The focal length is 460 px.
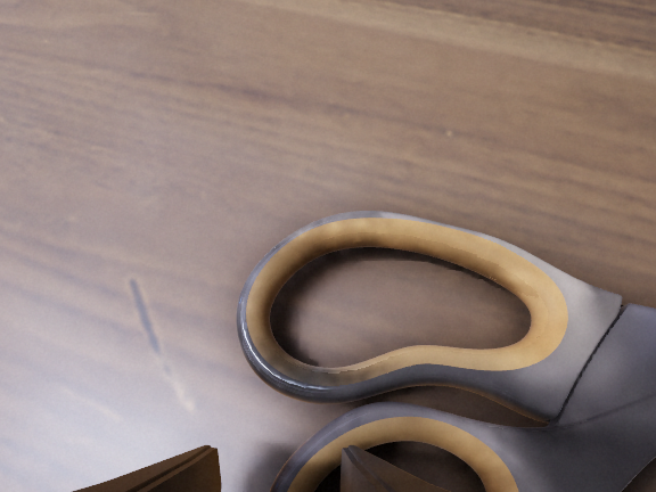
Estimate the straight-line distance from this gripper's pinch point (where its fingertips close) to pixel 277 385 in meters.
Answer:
0.015

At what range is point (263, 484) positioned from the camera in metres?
0.098

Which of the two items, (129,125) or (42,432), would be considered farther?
(129,125)

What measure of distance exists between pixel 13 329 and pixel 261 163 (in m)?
0.078

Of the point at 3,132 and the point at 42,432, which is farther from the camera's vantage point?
the point at 3,132

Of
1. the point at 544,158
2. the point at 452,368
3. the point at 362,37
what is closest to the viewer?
the point at 452,368

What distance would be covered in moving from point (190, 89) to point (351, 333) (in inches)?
3.64

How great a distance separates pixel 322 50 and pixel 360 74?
1.6 centimetres

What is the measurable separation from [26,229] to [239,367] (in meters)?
0.075

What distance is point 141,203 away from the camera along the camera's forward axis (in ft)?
0.419

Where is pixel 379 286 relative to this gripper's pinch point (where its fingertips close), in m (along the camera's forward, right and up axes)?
(0.026, 0.022, 0.032)

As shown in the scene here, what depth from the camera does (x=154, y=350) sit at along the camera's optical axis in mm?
110

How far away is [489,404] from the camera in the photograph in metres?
0.102

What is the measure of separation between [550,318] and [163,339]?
88 millimetres

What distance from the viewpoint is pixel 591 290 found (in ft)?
0.327

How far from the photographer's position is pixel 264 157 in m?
0.132

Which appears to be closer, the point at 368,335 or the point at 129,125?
the point at 368,335

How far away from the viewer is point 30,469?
0.101 m

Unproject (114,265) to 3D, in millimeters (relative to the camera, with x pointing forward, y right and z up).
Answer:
(120, -57, -5)

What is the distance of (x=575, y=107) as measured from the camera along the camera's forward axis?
0.436 ft

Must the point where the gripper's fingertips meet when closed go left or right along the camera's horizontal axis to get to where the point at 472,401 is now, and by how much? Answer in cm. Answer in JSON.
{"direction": "right", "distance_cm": 4.1}

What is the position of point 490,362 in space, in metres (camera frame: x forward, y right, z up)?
(0.094, 0.032, -0.023)

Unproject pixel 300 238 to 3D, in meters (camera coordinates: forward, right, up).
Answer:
(0.103, -0.006, 0.002)

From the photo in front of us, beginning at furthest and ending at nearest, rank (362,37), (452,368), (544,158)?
(362,37)
(544,158)
(452,368)

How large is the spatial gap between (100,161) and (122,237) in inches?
1.11

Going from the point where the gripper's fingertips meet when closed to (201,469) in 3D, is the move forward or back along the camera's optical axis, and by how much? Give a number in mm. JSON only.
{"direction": "back", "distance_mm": 17}

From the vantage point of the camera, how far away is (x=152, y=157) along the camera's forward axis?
0.134m
